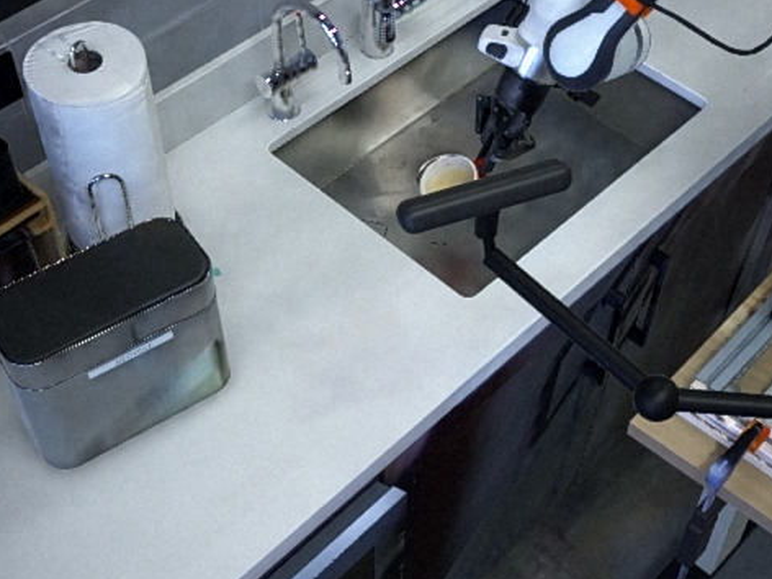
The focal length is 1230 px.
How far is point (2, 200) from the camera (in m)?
1.453
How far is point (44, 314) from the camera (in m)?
1.345
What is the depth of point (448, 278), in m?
1.893
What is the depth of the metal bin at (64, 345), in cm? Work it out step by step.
Real size ~ 25.0 cm
Opposite edges: (9, 390), (215, 294)
Size in pixels = sqrt((215 - 9)**2 + (390 - 294)**2) = 227 px
Distance from the camera = focal length * real size / size in pixels = 1230 * 25.0 / 227 = 135.5 cm
